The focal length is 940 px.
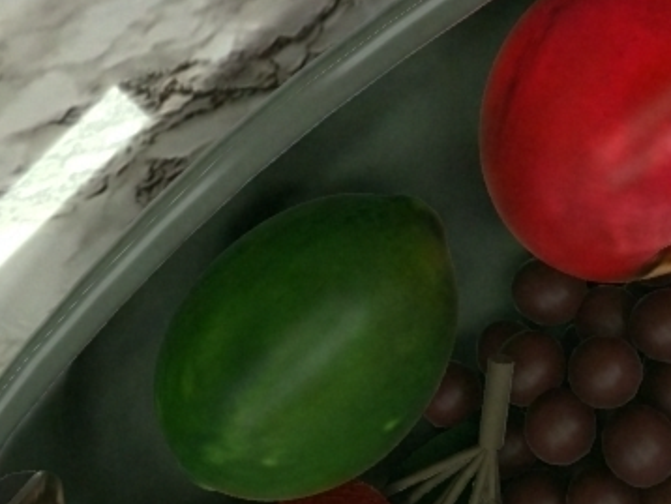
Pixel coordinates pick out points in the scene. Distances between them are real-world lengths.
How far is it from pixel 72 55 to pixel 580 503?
0.559 feet

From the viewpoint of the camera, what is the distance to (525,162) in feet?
0.628

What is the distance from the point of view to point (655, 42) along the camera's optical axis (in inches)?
6.85

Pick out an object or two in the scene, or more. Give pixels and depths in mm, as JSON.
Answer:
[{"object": "green oval fruit", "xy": [321, 407], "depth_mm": 206}, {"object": "red apple", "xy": [581, 158], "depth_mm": 181}]

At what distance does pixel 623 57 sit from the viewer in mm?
176

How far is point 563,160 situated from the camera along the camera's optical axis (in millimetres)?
184

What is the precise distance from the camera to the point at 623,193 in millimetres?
180

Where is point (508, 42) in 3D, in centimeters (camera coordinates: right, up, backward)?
(3.8, 4.6, -20.3)

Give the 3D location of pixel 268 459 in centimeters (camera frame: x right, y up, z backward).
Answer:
(-1.5, -4.7, -21.3)

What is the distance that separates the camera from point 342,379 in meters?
0.205

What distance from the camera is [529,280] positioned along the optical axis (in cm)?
24.9

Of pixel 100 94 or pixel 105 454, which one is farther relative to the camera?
pixel 105 454

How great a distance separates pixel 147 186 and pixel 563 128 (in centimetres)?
12.0

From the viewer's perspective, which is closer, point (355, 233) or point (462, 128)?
point (355, 233)

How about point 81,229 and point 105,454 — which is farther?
point 105,454

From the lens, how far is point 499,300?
0.269 m

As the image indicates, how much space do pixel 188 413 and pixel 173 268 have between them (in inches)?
2.25

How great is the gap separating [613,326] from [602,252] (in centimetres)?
5.6
